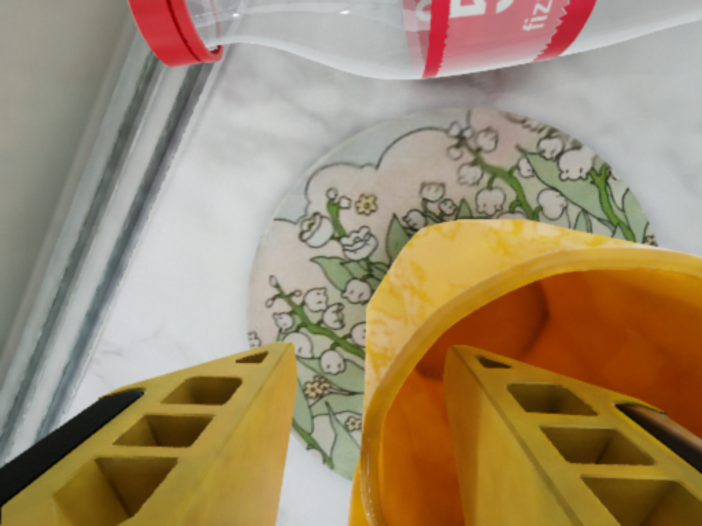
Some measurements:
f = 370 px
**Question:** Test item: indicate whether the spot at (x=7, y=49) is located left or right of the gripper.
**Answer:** left

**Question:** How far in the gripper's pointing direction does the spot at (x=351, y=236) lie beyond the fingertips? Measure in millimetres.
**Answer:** 70 mm

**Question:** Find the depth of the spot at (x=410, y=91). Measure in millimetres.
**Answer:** 148 mm

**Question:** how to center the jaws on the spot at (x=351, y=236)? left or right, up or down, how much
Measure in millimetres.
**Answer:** left: 7 mm and up: 0 mm

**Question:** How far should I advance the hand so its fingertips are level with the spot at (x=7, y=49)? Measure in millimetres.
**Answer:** 87 mm

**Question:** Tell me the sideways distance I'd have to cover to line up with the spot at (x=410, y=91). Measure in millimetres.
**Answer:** right: 15 mm

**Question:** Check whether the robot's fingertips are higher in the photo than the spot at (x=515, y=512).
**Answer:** yes

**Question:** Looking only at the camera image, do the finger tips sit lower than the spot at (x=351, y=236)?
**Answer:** yes

